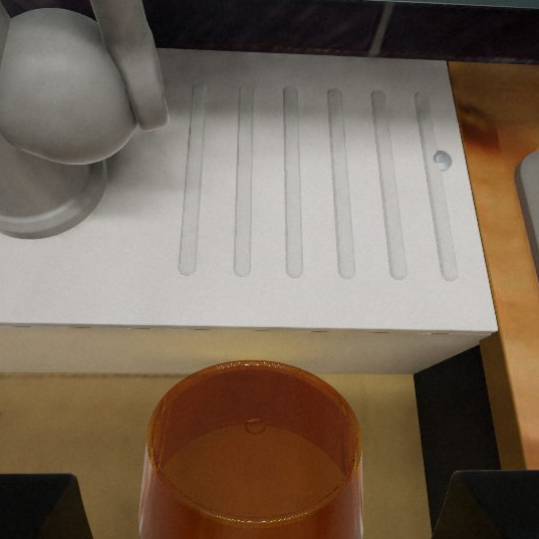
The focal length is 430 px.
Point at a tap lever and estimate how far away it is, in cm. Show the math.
Position in the image: (125, 14)
Edges: (113, 61), (155, 47)
Size in pixels = √((155 − 113)² + (61 − 47)²) = 44 px
Actual size ≈ 1.1 cm
Distance from the camera = focal length × actual size ÷ size in pixels = 430 × 1.1 ÷ 44 = 10.8 cm
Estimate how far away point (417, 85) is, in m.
0.189
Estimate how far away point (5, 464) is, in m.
0.218
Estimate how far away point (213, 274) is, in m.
0.153
